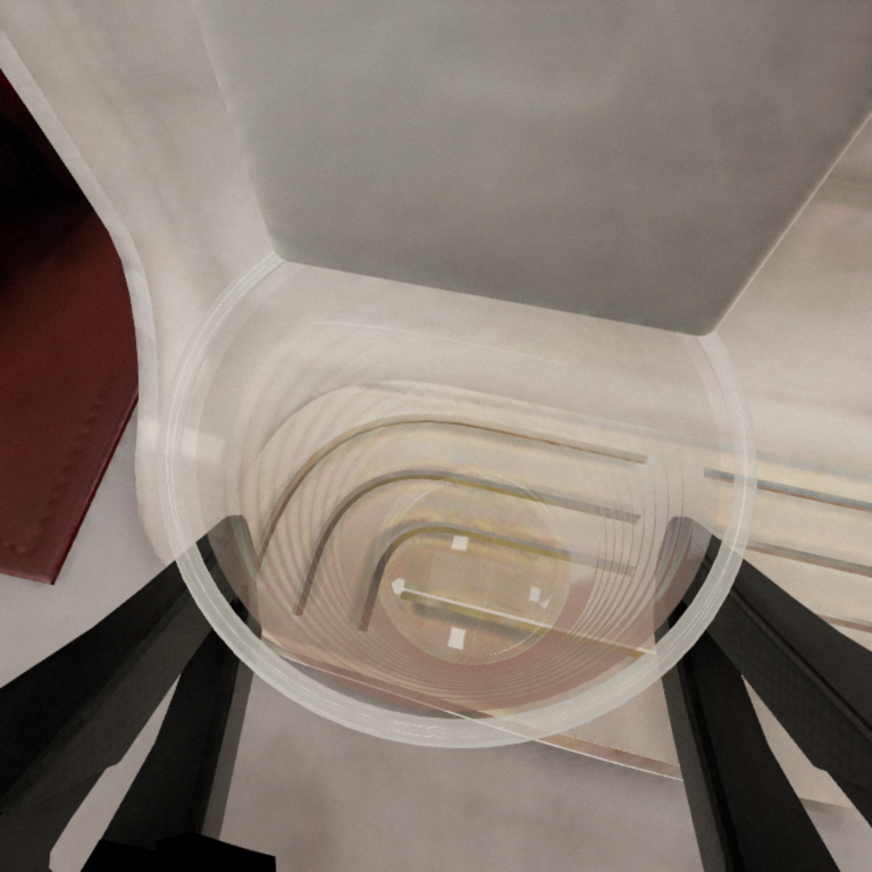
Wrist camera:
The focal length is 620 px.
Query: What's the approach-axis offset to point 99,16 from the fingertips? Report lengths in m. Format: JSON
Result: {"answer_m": 0.04}
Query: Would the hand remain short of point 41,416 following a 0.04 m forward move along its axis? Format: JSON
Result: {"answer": true}
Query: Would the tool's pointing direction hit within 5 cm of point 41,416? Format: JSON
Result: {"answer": false}
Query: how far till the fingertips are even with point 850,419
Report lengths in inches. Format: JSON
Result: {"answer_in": 2}
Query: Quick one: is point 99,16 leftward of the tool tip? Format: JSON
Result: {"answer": true}
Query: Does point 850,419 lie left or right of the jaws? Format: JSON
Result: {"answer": "right"}
